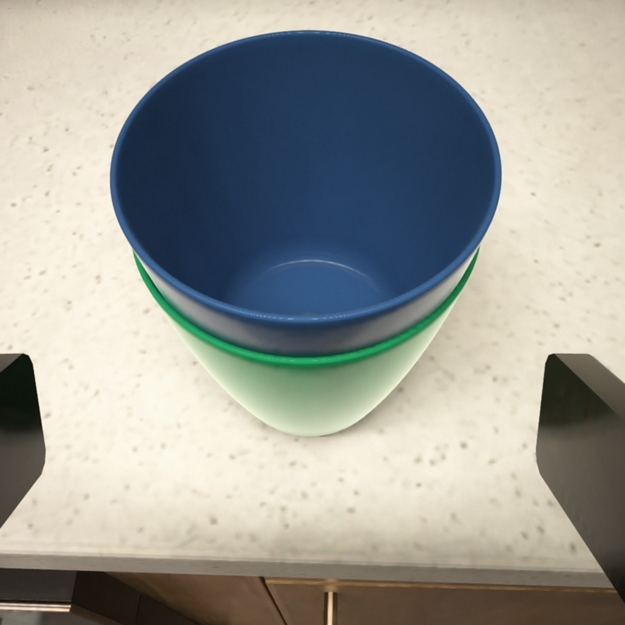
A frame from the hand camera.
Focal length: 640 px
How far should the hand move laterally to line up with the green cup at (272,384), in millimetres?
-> left by 5 mm
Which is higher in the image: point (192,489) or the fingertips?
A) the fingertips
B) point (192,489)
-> A
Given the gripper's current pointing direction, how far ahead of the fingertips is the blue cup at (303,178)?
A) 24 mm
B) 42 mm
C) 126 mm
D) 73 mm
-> D
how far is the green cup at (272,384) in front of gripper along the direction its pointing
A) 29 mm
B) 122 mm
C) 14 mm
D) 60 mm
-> C
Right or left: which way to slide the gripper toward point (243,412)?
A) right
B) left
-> B
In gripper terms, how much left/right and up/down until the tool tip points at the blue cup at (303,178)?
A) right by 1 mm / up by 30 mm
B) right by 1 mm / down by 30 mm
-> A
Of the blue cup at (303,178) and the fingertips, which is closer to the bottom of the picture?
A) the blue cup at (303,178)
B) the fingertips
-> B
